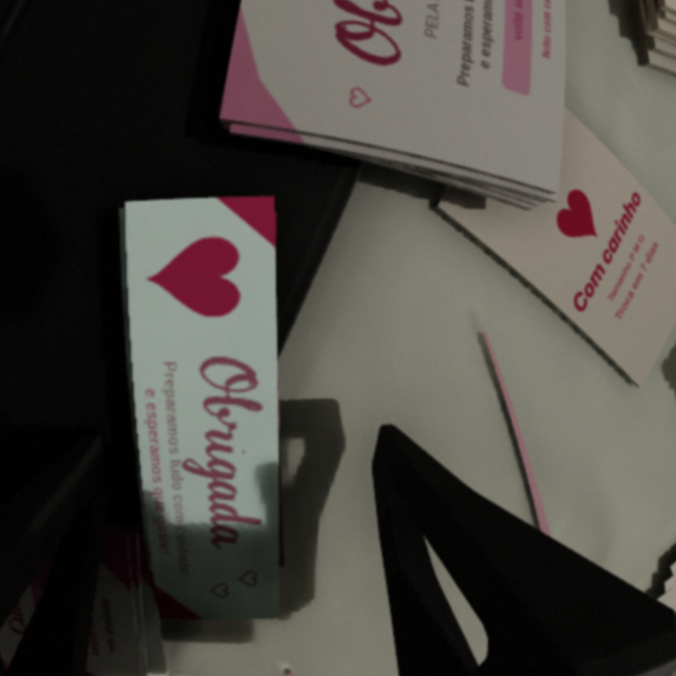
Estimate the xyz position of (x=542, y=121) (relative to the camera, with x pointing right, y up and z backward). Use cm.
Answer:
(4.5, 4.5, -9.8)

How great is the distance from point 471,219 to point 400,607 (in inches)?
3.59

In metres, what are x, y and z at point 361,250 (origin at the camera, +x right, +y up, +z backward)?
(0.006, 0.021, -0.126)

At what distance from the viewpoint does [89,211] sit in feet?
0.330

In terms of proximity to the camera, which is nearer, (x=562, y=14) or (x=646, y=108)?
(x=562, y=14)

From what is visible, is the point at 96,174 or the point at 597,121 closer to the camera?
the point at 96,174

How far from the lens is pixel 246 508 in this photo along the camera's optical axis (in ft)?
0.310

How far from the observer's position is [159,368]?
0.287 ft

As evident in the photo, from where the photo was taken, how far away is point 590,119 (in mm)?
132

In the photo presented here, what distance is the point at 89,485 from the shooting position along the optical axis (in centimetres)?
9.5

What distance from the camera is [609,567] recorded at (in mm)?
161

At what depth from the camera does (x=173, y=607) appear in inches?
3.77

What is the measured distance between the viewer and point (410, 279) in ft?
0.425

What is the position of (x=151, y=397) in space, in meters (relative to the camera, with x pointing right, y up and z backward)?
(-0.033, -0.011, -0.088)

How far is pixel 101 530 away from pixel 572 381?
0.132 meters

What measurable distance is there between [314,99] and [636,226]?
0.105 meters

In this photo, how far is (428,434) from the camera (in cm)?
13.7

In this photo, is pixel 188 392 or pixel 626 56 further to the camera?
pixel 626 56

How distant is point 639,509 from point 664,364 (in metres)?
0.052

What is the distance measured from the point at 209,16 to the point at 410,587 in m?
0.129

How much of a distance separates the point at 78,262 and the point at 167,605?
0.077 metres
